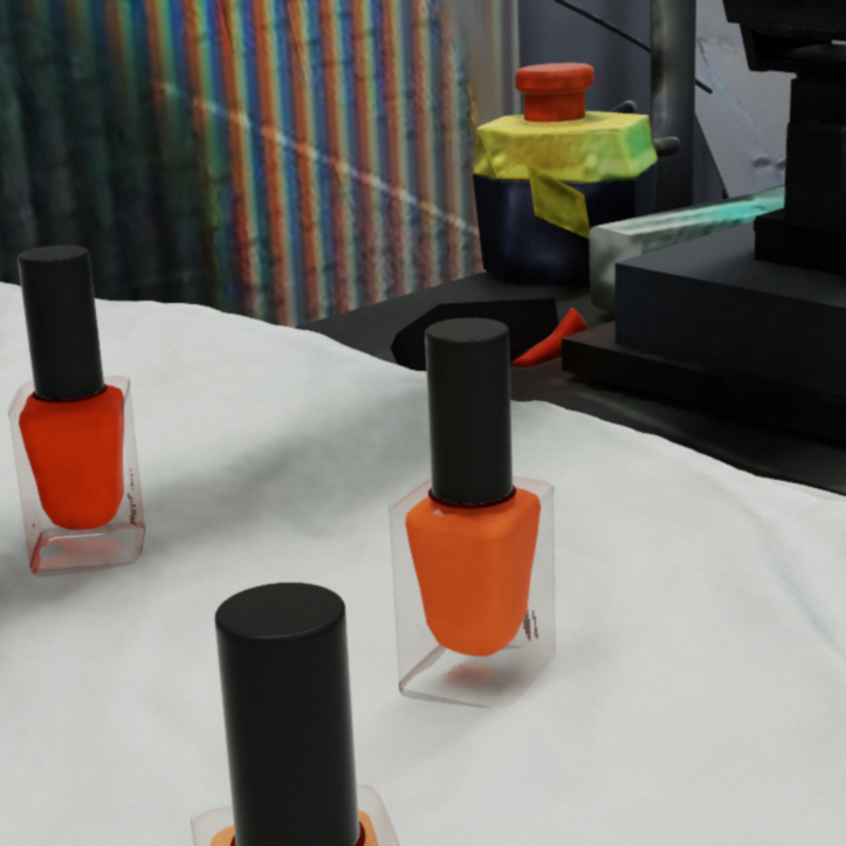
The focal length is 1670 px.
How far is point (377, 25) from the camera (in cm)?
172.9
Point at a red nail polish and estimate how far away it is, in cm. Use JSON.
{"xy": [95, 445], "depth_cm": 40.8}
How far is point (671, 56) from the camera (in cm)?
102.4
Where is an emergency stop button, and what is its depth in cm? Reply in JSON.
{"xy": [530, 165], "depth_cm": 80.0}
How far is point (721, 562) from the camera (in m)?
0.411
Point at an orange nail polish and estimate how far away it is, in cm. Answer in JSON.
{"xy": [477, 562], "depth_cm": 33.6}
